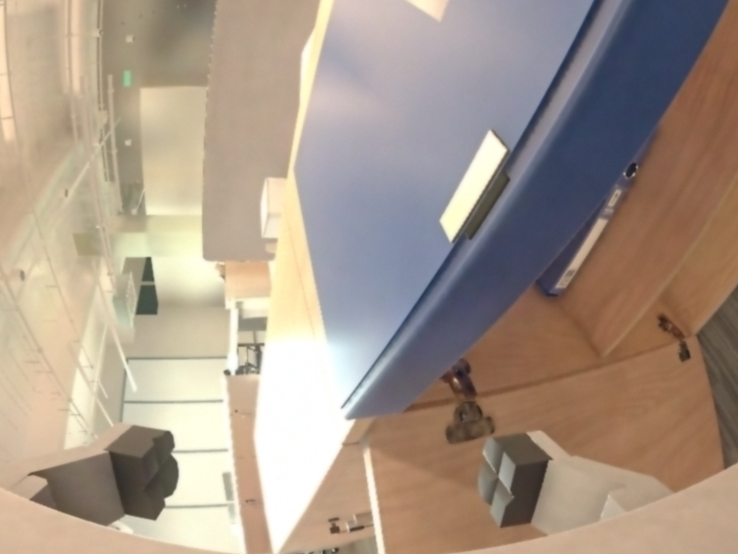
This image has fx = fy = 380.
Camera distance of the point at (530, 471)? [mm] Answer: 71
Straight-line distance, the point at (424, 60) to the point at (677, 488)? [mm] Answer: 750
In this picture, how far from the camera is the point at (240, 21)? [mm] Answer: 900
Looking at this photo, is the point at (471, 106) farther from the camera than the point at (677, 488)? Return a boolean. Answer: false
